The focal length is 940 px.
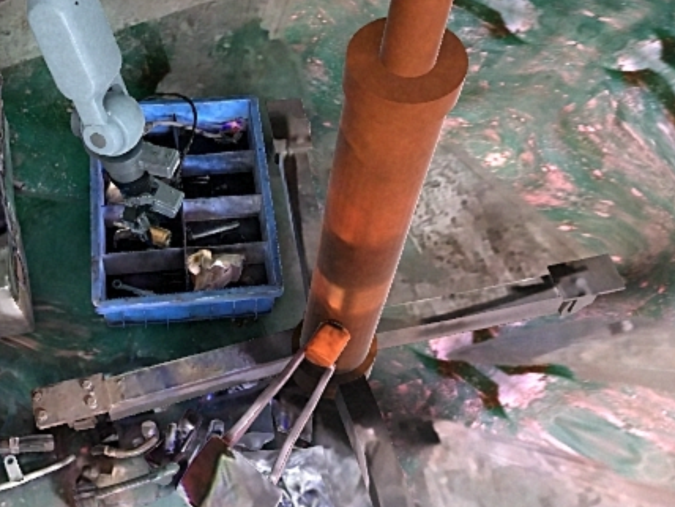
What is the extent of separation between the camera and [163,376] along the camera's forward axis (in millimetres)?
1477

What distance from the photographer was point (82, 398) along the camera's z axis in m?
1.433

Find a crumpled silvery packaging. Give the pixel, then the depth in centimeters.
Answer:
[314, 488], 149.5 centimeters

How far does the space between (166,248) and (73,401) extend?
1.063 ft

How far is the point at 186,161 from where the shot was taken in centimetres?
174.7

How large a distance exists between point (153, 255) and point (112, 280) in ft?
0.313

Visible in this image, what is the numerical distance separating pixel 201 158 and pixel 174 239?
16.1cm

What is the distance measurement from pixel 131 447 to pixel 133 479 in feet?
0.160

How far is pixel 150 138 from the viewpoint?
1824 mm

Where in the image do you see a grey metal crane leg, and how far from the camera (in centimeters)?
(51, 408), 141.5 centimeters

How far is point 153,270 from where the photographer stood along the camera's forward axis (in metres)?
1.672

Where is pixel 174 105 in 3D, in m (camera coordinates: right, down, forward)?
(-0.314, -0.283, 1.761)

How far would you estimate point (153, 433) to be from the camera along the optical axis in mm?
1490

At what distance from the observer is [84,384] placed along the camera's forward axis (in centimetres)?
144.0

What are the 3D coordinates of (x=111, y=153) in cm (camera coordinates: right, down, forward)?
(-34.8, -15.2, 140.6)

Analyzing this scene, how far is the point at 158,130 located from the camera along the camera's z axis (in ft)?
5.952
